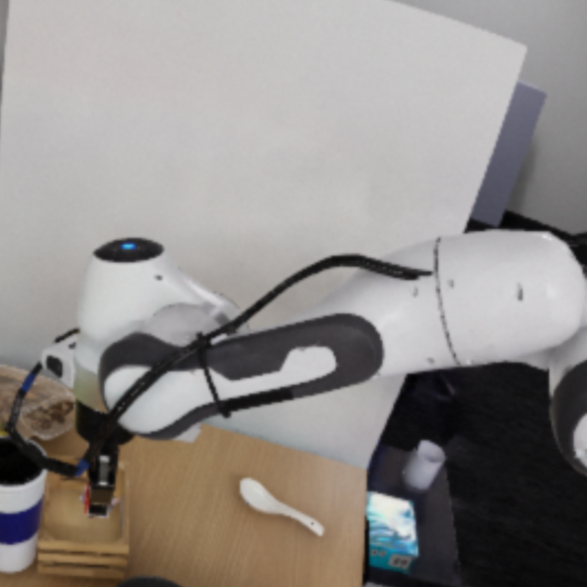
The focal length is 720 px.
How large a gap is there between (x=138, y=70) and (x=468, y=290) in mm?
635

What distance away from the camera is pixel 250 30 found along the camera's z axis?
93.5 centimetres

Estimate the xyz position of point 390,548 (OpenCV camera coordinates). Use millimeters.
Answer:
(175, 431, 1173)

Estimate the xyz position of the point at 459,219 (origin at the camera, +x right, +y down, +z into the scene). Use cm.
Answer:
(23.9, -11.2, 101.8)

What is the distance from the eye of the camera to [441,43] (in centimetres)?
91.7

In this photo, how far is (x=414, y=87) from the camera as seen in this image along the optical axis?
0.948 m

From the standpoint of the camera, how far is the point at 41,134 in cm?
102.4

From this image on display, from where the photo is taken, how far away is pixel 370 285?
568 mm

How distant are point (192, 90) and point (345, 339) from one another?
567 mm

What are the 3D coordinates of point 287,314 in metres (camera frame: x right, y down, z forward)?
(-0.009, 0.033, 1.116)

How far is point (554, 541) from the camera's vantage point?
228.9cm

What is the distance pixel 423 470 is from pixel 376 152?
696 millimetres

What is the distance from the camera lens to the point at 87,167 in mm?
1043

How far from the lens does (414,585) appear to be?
1201 mm

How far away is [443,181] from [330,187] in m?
0.161

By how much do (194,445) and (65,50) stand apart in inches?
24.76

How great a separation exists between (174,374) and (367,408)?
0.641 m

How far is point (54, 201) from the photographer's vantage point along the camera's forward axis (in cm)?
107.1
